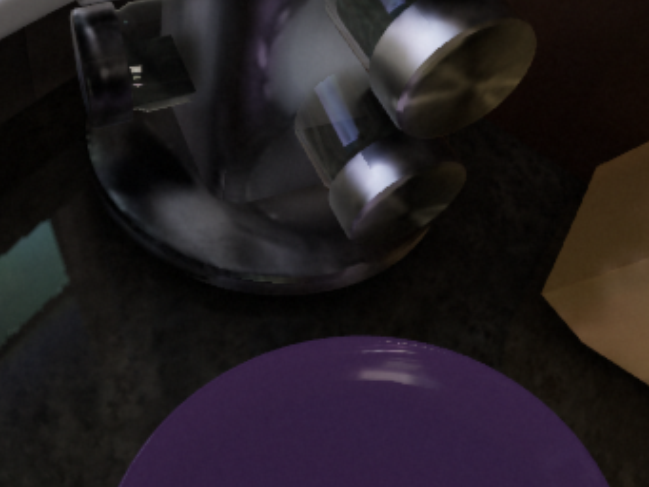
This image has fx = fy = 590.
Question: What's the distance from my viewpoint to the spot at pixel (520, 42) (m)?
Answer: Somewhere near 0.144 metres.

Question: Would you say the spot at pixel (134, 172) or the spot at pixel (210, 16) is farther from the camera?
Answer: The spot at pixel (134, 172) is further.

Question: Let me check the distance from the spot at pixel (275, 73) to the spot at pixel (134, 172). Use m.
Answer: Estimated: 0.089 metres.

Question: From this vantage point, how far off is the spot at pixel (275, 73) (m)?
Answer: That's 0.184 metres.

